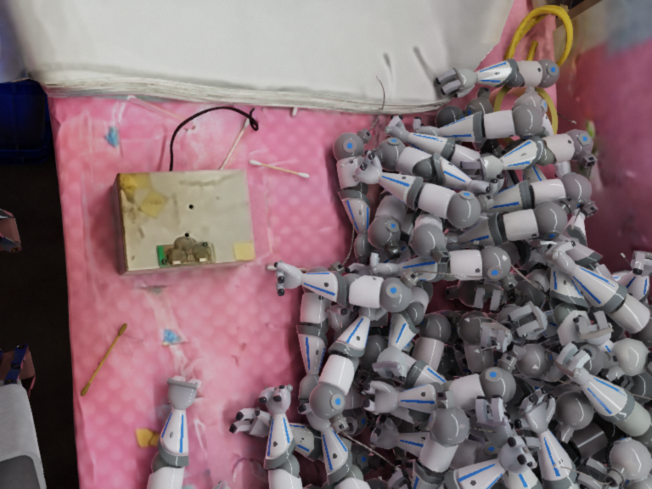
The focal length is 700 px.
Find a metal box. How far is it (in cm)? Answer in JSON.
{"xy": [209, 208], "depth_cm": 66.9}
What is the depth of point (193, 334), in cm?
70.2
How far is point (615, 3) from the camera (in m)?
0.816
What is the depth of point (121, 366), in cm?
67.4
